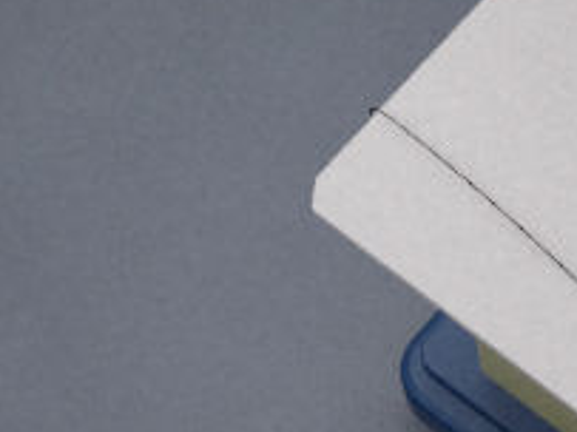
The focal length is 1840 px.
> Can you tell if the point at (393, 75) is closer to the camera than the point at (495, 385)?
no
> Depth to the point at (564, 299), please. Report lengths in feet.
6.0 feet
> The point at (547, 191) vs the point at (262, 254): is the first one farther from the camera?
no
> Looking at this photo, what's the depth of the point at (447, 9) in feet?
9.6 feet
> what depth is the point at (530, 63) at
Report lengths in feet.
6.4 feet
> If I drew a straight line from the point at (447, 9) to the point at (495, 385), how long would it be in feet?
2.4 feet
